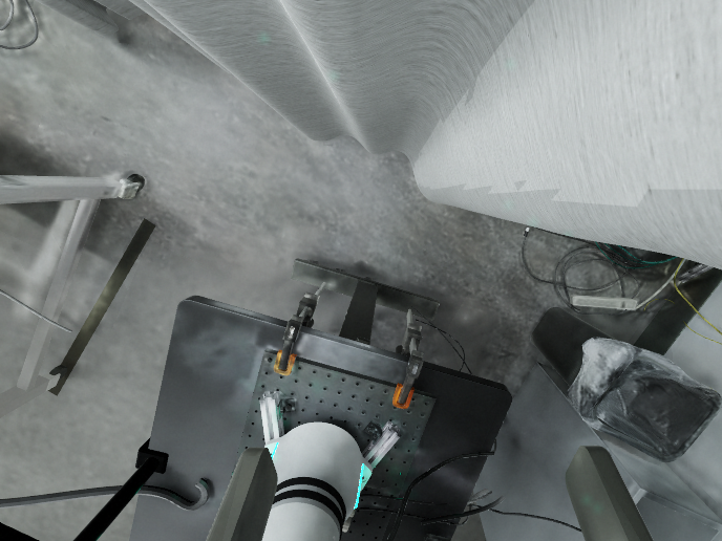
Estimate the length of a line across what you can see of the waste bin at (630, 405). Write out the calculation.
Real size ≈ 27.1 cm
Edge pixels: (597, 429), (637, 348)
Size in pixels = √((637 − 597)² + (429 − 348)²) = 90 px
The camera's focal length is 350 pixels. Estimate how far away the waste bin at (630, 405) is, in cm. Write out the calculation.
Distance = focal length × real size / size in pixels = 350 × 27.1 / 90 = 105.4 cm
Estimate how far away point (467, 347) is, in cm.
151.5
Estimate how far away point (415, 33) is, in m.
0.339
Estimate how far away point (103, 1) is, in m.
1.019
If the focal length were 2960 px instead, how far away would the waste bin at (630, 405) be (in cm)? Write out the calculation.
Distance = focal length × real size / size in pixels = 2960 × 27.1 / 90 = 891.3 cm
